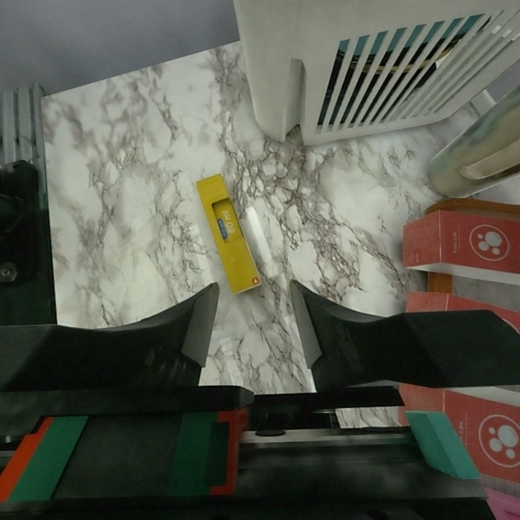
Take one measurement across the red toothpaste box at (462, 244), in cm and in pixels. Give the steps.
True size ≈ 7.2 cm
Edges: (458, 276), (467, 214)
Size in pixels = √((467 - 458)² + (276 - 214)²) = 63 px
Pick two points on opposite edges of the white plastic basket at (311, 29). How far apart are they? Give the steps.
True size ≈ 31.3 cm
Edges: (246, 72), (505, 72)
Size in pixels = 505 - 246 = 259 px
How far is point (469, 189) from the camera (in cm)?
21.2
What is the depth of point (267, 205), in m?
0.244
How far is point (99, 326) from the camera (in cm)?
22.2
